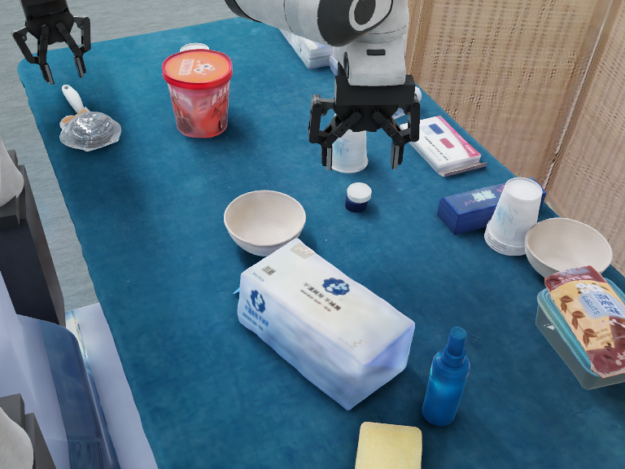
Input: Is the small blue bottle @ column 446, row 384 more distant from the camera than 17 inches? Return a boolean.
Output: true
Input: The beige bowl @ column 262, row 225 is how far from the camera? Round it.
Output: Roughly 43 inches.
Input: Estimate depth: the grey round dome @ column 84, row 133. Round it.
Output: The depth is 48 inches.
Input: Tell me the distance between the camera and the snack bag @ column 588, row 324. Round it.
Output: Roughly 34 inches from the viewpoint.
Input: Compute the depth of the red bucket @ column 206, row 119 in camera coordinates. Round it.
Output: Depth: 49 inches.
